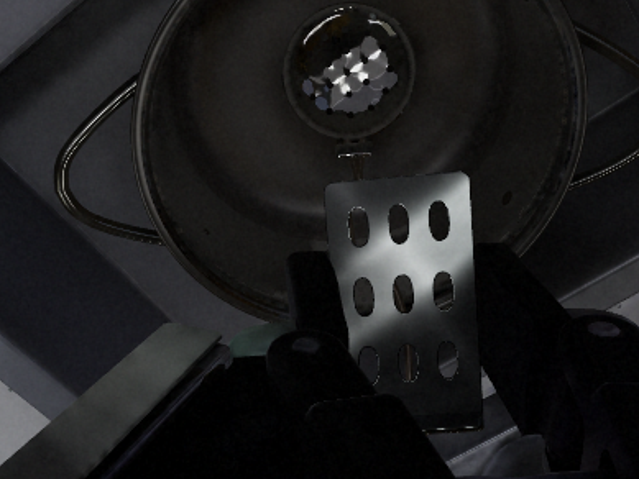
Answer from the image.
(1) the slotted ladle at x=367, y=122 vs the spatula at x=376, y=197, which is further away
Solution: the slotted ladle
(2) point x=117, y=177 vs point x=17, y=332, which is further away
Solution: point x=117, y=177
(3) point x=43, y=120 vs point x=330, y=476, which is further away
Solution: point x=43, y=120
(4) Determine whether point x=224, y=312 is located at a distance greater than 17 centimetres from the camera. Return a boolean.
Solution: true
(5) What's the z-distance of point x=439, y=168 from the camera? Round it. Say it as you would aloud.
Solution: thirty-two centimetres
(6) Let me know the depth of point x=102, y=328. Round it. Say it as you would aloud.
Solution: thirty-one centimetres
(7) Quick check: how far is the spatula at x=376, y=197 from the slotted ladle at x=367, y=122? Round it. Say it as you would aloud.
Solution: thirteen centimetres
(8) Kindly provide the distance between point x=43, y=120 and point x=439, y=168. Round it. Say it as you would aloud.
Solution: fourteen centimetres
